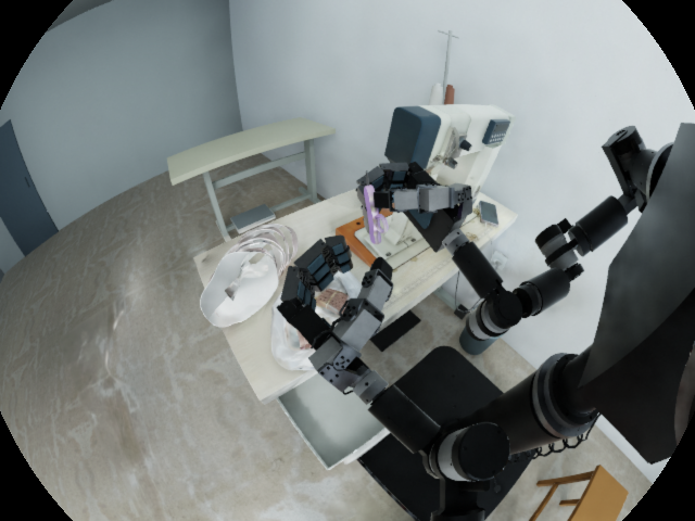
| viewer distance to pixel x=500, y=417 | 40.0 cm |
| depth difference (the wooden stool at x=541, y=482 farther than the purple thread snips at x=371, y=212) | 29.7 cm |
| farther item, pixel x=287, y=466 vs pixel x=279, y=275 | pixel x=287, y=466 |
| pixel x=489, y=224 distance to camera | 91.6 cm |
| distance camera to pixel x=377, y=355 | 136.6 cm |
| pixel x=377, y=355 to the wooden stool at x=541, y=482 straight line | 121.0 cm |
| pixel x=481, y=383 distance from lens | 84.6 cm |
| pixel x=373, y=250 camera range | 78.5 cm |
